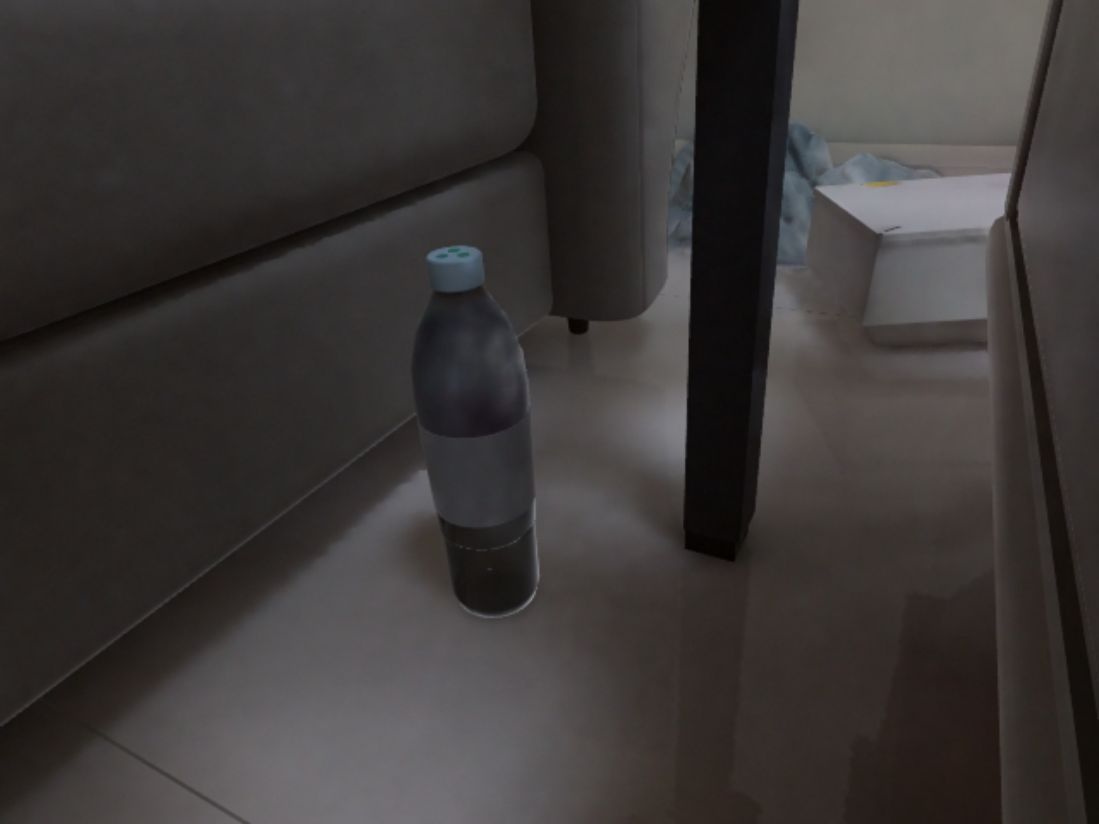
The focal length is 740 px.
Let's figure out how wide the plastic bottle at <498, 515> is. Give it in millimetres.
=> Probably around 66 mm.
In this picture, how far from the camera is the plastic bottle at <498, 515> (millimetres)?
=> Depth: 456 mm.
